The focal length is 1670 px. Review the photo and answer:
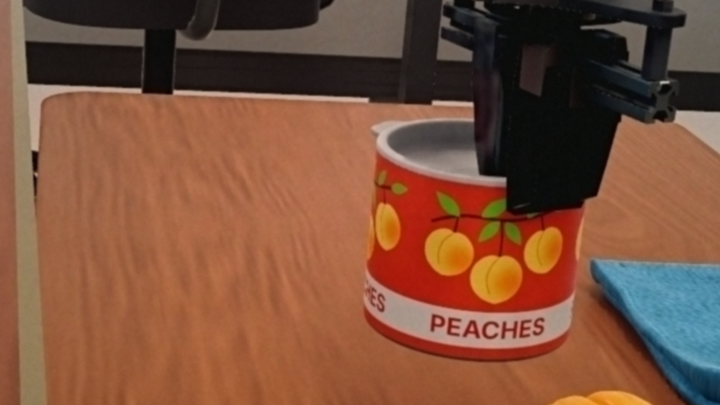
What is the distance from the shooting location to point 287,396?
0.586 meters

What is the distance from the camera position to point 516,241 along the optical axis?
0.475 metres

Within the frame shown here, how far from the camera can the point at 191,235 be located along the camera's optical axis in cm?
74.2

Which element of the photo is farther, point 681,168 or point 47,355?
point 681,168

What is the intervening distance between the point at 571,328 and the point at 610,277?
3.2 cm

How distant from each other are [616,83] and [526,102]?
0.030m

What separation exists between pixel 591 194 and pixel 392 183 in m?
0.058

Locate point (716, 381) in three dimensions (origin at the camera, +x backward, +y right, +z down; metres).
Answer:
(-0.592, 0.126, 0.064)

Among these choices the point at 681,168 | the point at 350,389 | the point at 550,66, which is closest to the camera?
the point at 550,66

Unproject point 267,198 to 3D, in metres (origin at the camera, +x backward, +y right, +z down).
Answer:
(-0.804, -0.044, -0.002)

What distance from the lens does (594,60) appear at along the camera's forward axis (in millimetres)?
440

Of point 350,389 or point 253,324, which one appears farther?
point 253,324

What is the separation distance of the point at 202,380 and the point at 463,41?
0.172 m

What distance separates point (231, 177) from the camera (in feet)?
2.726

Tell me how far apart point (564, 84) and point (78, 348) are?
24.4 cm

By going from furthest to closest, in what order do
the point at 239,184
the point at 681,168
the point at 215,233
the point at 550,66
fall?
the point at 681,168 > the point at 239,184 > the point at 215,233 > the point at 550,66

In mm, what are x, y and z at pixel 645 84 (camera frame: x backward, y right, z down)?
(-422, 72, -30)

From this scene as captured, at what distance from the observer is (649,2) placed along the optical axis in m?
0.430

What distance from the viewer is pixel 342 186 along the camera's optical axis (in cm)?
83.3

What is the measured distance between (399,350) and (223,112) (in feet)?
1.139

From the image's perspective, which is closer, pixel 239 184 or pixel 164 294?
pixel 164 294

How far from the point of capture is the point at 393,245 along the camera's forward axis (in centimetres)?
48.8

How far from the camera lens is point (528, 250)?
47.7 cm
